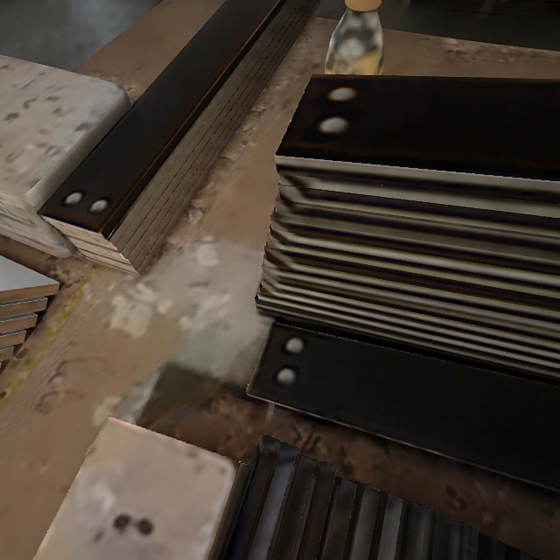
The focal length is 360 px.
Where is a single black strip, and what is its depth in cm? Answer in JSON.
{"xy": [393, 379], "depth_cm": 30.5}
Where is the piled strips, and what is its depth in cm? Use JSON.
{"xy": [344, 213], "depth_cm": 21.5}
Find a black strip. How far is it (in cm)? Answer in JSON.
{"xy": [138, 136], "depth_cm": 40.7}
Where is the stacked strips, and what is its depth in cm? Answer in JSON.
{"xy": [150, 243], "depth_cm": 40.9}
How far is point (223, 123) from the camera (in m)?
0.489
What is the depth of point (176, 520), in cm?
22.4
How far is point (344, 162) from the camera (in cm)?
17.9
